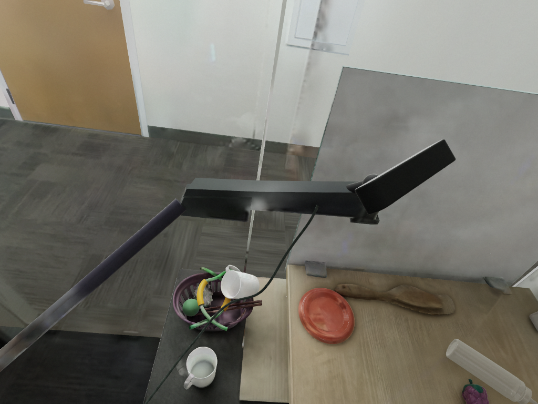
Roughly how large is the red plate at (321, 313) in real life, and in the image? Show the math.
Actual size ≈ 14.4 cm
Opposite edges: (304, 294), (348, 337)
Size in the image = √((348 − 304)² + (337 − 294)²) = 62 px
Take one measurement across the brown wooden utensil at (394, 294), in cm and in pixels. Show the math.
Actual size ≈ 30.9 cm
Opposite edges: (342, 284), (454, 306)
Size in the image = √((454 − 342)² + (306 − 284)²) = 114 px
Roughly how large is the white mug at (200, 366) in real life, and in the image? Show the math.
Actual size ≈ 9.9 cm
Opposite edges: (198, 387), (203, 346)
Size in the image = √((203 − 198)² + (387 − 346)²) = 41 px
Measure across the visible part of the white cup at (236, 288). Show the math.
Actual size ≈ 7.6 cm
Opposite edges: (232, 298), (245, 273)
Size in the image = √((245 − 232)² + (298 − 273)²) = 28 px
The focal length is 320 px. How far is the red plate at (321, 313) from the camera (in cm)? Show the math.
Distance = focal length × actual size / size in the image = 320 × 14.4 / 62 = 74.3 cm
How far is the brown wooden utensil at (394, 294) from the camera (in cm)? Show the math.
Distance = focal length × actual size / size in the image = 320 × 30.9 / 114 = 86.7 cm
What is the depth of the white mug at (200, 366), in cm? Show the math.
Distance = focal length × actual size / size in the image = 320 × 9.9 / 41 = 77.3 cm
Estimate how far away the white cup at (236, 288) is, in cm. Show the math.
Distance = focal length × actual size / size in the image = 320 × 7.6 / 28 = 86.9 cm
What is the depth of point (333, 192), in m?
0.46
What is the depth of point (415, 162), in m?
0.38
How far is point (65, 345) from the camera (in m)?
1.33
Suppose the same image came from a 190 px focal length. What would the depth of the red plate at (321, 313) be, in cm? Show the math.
Distance = focal length × actual size / size in the image = 190 × 14.4 / 62 = 44.1 cm
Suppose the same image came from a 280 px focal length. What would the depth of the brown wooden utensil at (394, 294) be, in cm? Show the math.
Distance = focal length × actual size / size in the image = 280 × 30.9 / 114 = 75.9 cm
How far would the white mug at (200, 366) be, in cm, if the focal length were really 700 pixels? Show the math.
Distance = focal length × actual size / size in the image = 700 × 9.9 / 41 = 169.0 cm
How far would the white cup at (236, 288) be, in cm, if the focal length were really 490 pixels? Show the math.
Distance = focal length × actual size / size in the image = 490 × 7.6 / 28 = 133.0 cm
